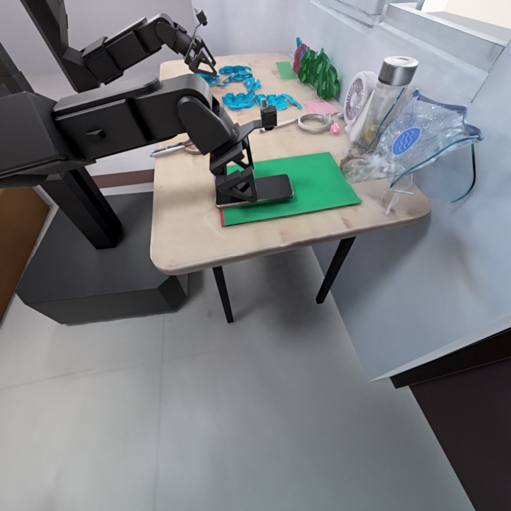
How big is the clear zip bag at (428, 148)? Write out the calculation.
True size ≈ 17.6 cm
Edge pixels: (382, 132), (477, 165)
Size in the image = √((477 - 382)² + (165 - 132)²) = 101 px
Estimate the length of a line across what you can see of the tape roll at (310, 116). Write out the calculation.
True size ≈ 9.2 cm
Edge pixels: (298, 123), (330, 123)
Size in the image = 330 - 298 = 32 px
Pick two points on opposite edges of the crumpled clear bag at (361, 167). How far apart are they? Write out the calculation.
True size ≈ 8.2 cm
Edge pixels: (340, 170), (378, 165)
Size in the image = √((378 - 340)² + (170 - 165)²) = 38 px
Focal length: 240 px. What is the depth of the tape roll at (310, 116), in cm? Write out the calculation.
Depth = focal length · true size / size in the image = 240 · 9.2 / 32 = 69.0 cm
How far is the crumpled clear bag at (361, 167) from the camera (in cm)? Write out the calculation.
Depth = focal length · true size / size in the image = 240 · 8.2 / 38 = 51.8 cm
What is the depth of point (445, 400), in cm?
76.3
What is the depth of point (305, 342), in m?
1.03
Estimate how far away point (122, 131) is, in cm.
35.6
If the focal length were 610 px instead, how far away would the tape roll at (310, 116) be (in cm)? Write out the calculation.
Depth = focal length · true size / size in the image = 610 · 9.2 / 32 = 175.4 cm
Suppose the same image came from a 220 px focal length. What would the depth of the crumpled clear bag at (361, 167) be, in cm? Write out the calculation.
Depth = focal length · true size / size in the image = 220 · 8.2 / 38 = 47.5 cm
